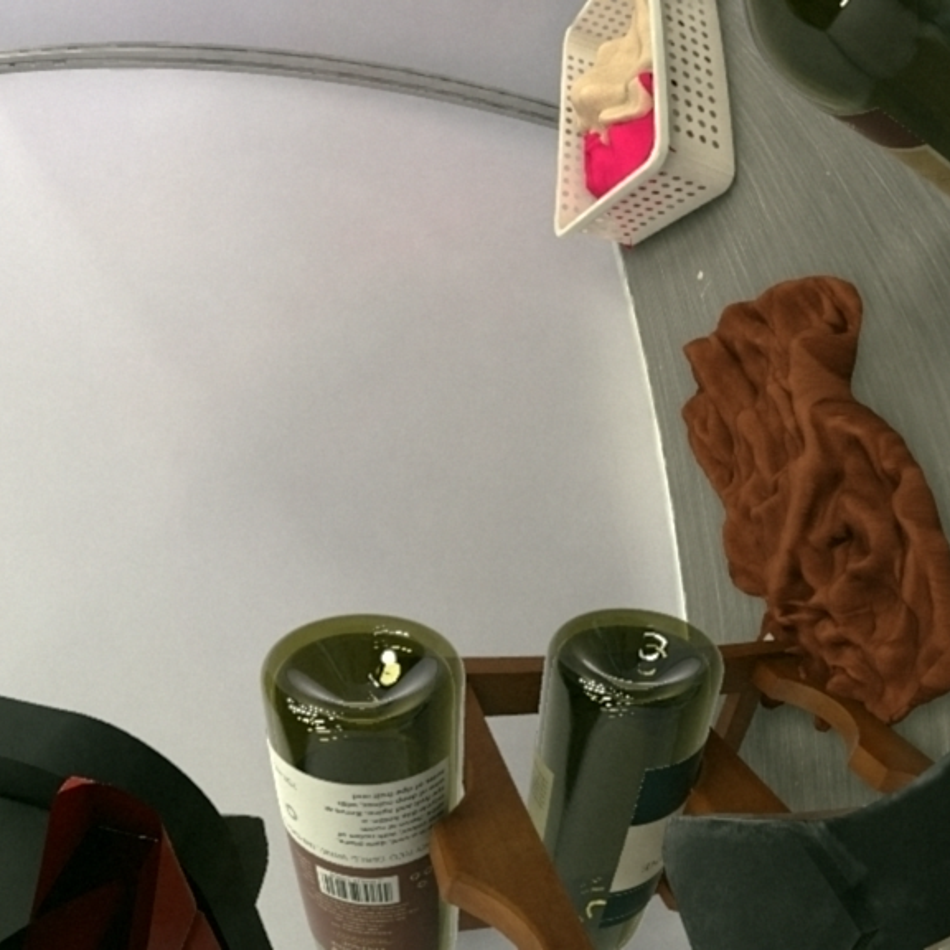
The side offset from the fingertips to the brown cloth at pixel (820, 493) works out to 0.20 m right.
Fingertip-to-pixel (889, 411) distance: 0.33 m.
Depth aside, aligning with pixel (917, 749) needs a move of 0.24 m right and 0.10 m down.
